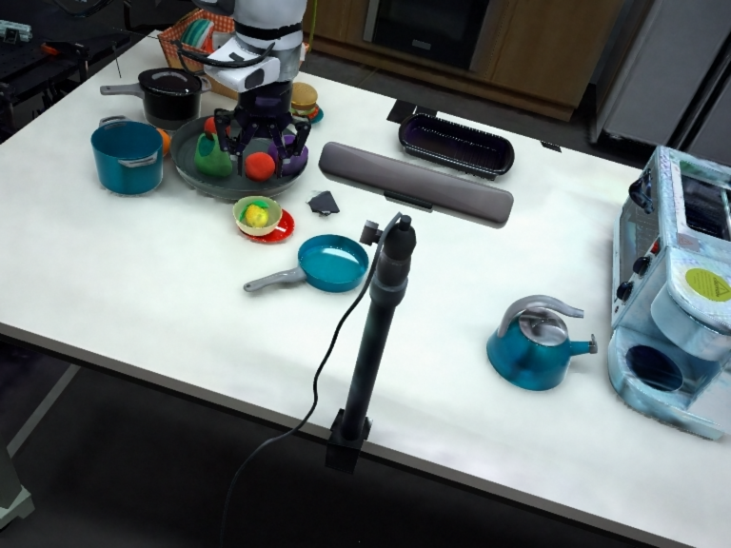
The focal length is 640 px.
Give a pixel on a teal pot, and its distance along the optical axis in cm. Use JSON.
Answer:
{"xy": [135, 162], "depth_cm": 103.0}

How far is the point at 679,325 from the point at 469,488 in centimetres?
34.9

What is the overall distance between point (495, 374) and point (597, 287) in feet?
1.02

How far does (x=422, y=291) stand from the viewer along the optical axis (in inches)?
41.26

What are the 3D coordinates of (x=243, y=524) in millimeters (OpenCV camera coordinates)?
(-284, 581, 1492)

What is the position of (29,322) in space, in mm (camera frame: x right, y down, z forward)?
(-454, 66, 868)

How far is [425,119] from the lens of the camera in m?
1.41

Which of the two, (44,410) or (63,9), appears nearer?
(63,9)

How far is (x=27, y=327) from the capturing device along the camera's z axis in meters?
0.86

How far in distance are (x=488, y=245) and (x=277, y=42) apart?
0.54 m

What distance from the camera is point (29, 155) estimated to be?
112.1 centimetres

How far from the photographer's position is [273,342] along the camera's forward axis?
3.014 feet

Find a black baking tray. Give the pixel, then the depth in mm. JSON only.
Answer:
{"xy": [446, 147], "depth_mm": 1380}

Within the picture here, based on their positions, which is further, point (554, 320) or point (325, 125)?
point (325, 125)

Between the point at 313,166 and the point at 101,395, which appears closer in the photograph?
the point at 313,166

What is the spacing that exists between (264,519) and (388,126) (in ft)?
3.12

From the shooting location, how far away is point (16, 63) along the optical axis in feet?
4.18

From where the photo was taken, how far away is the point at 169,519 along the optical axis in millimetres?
1471

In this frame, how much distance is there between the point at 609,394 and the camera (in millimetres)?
959

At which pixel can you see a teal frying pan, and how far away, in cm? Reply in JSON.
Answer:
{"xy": [346, 261], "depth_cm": 106.1}

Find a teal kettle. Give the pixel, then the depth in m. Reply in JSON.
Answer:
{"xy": [505, 345], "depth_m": 0.930}
